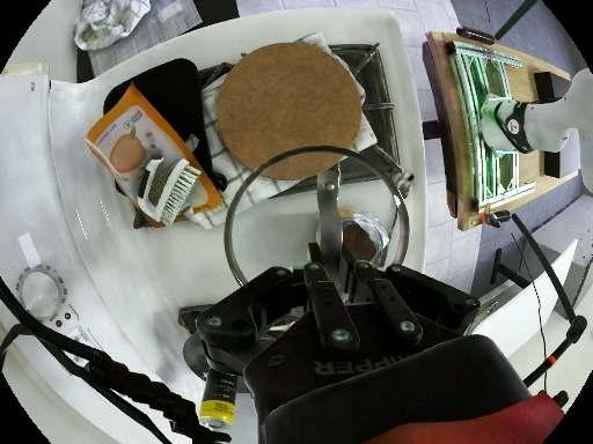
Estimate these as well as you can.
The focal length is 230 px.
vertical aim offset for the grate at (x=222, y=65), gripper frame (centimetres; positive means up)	20.1
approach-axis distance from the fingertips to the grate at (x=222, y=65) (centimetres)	13.7
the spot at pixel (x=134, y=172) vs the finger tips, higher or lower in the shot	higher
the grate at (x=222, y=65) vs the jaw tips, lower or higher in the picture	higher
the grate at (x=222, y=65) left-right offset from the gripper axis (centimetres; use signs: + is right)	-11.0
